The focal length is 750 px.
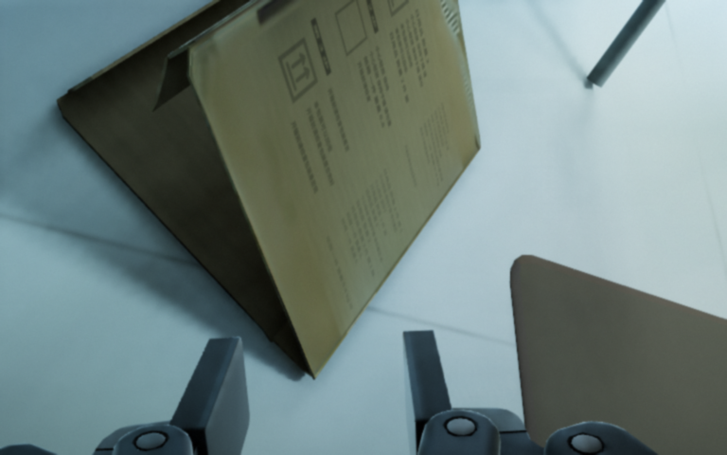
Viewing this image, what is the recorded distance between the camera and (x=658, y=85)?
87.5 centimetres

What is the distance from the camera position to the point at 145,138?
42.3 cm

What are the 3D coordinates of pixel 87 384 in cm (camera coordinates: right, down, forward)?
(-13.3, 7.5, 35.9)

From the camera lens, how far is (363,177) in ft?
1.493

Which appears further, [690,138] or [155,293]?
[690,138]

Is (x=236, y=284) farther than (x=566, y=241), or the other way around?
(x=566, y=241)

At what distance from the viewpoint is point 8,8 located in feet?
1.322

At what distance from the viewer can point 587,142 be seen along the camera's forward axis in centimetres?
72.9

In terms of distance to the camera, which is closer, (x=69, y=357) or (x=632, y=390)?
(x=69, y=357)

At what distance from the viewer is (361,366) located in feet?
1.520

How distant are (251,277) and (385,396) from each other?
0.115 m

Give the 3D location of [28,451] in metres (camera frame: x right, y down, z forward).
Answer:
(-0.051, 0.034, 0.114)

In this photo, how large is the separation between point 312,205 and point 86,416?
15.7 centimetres

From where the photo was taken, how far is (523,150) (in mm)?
657

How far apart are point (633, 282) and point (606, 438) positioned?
24.32 inches

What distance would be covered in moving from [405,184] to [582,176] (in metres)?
0.268

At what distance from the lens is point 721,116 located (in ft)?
3.151

